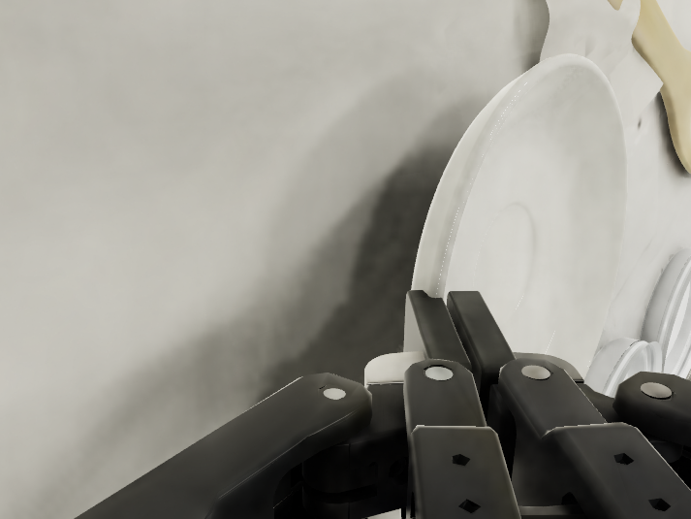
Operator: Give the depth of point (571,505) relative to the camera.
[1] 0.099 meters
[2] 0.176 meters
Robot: [1] 0.099 meters
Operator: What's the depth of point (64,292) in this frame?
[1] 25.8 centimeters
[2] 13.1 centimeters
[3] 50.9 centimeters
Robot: [2] 13.1 centimeters
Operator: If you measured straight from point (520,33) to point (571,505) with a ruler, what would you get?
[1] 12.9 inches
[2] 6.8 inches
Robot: [2] 6.8 inches
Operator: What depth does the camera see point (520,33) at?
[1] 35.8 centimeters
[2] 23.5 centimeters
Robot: [2] 23.5 centimeters
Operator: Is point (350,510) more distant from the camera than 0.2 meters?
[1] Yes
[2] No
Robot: [2] No
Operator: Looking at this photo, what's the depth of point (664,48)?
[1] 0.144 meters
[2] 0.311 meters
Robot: [2] 0.311 meters
